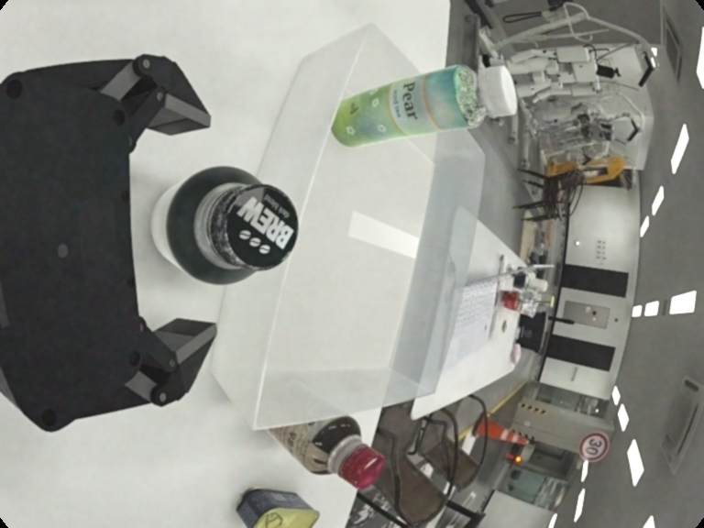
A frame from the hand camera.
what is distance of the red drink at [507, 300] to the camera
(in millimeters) About 1013 millimeters.
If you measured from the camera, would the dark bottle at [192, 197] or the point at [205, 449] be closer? The dark bottle at [192, 197] sits closer.
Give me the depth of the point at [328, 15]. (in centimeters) Roughly 26.5 centimeters from the viewpoint.
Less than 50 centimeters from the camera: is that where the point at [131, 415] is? Yep.
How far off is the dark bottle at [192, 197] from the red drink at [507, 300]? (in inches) I get 44.0 inches.
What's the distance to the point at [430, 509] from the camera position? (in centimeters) Maybe 103.2 centimeters.
